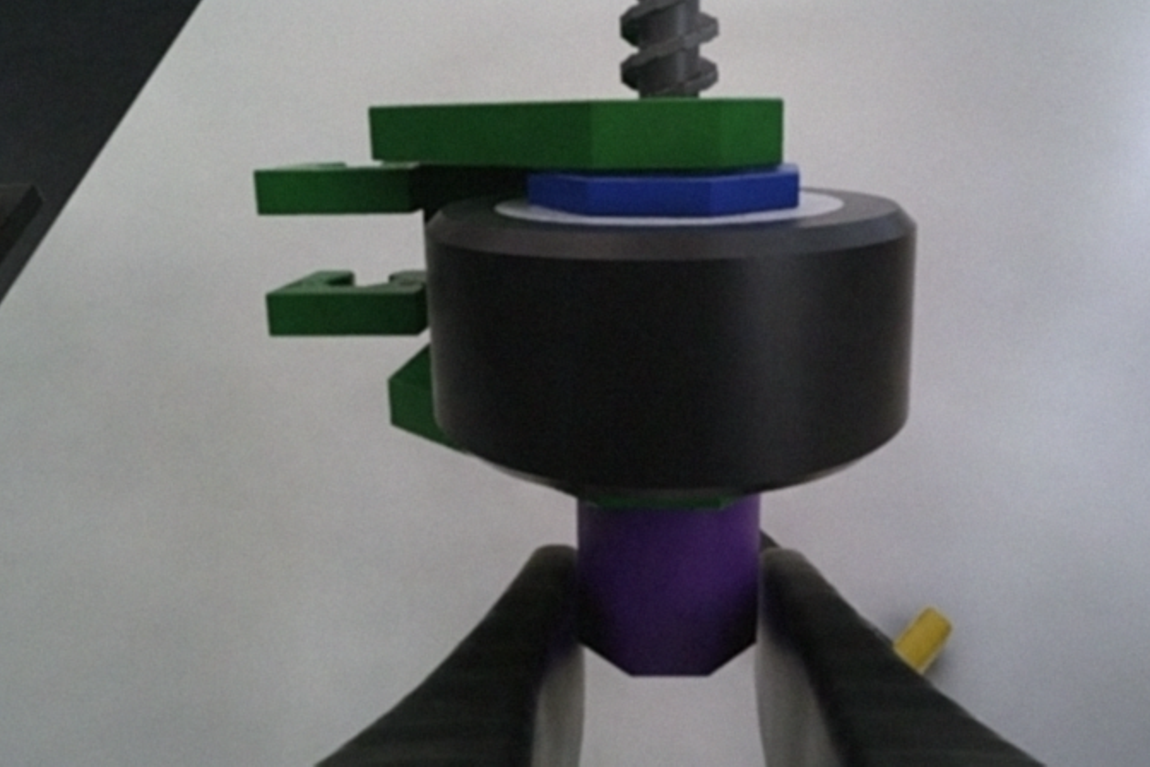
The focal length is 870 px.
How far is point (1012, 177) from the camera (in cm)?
30.8
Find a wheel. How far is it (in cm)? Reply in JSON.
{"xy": [545, 314], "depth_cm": 7.8}
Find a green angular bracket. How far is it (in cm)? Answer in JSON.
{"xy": [411, 175], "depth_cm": 13.1}
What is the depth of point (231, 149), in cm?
33.9
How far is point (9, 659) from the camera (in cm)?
17.9
